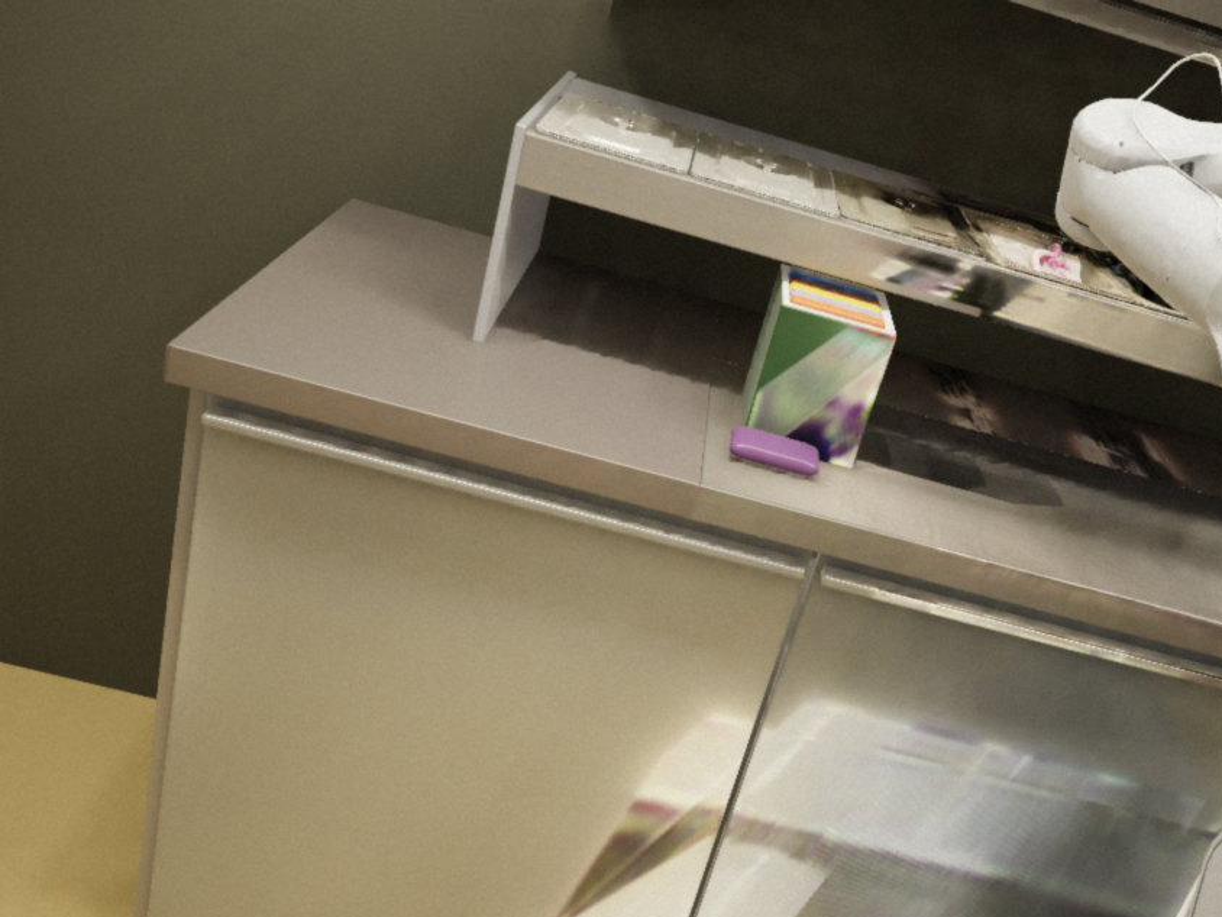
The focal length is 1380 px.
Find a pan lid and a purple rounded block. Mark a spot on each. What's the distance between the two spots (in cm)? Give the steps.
Pan lid: at (804, 184), depth ≈ 157.0 cm
Purple rounded block: at (752, 446), depth ≈ 145.3 cm
Offset in the image plane ≈ 31.4 cm
Depth offset = 157.0 - 145.3 = 11.7 cm
Straight-line distance = √(offset in the image plane² + depth offset²) = √(31.4² + 11.7²) = 33.5 cm
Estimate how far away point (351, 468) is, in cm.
140.8
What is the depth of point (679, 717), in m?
1.536
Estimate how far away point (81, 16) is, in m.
1.818
